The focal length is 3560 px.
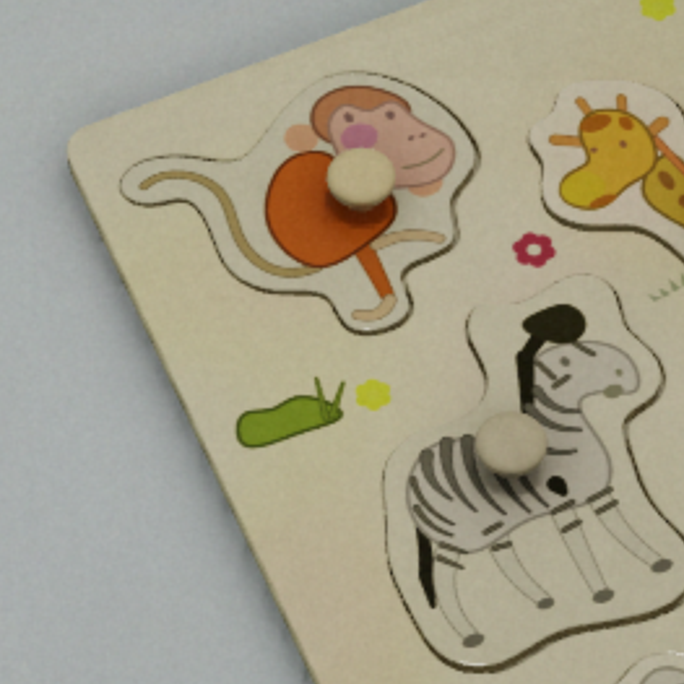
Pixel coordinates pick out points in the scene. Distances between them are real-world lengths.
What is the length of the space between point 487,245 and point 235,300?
4.8cm

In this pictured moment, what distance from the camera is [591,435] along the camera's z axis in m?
0.64

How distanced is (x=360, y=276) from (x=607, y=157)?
0.05 meters

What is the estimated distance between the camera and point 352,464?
64.0 centimetres

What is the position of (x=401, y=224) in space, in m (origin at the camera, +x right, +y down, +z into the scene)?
(0.011, -0.022, 0.669)

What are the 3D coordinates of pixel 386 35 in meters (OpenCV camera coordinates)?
(0.009, -0.060, 0.695)

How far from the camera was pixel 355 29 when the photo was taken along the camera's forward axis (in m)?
0.70

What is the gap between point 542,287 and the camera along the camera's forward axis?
660 mm

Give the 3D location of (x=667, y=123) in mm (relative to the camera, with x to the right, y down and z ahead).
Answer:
(62, -42, 681)

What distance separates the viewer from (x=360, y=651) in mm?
618

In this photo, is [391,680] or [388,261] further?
[388,261]

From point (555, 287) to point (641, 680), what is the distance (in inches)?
3.29

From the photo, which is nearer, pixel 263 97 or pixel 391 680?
pixel 391 680

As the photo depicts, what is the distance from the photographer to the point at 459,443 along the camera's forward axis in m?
0.64

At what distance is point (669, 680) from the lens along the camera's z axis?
2.012 ft

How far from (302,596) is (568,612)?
4.7 centimetres

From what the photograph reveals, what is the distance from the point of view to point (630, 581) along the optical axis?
24.59 inches

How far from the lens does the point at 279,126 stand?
683 mm

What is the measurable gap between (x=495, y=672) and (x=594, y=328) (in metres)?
0.07

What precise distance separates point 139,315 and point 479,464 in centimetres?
7.3
